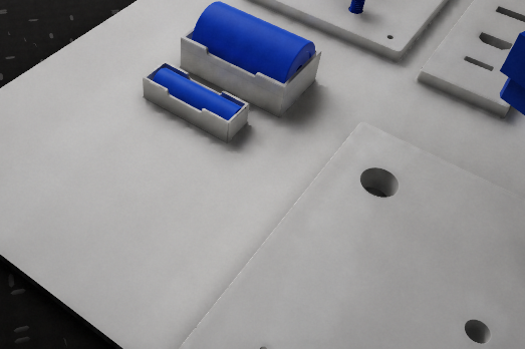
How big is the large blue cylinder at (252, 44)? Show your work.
Real size: about 6.0 cm
Opposite edges: (197, 20), (302, 66)
Size in pixels = sqrt((302 - 197)^2 + (66 - 20)^2) = 115 px
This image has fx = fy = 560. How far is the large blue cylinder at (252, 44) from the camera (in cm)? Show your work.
Distance = focal length * real size / size in pixels = 560 * 6.0 / 115 = 29.2 cm
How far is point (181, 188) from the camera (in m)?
0.257
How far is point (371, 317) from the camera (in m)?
0.204
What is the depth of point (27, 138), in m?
0.273
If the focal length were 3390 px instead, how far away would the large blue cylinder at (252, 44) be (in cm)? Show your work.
Distance = focal length * real size / size in pixels = 3390 * 6.0 / 115 = 176.9 cm
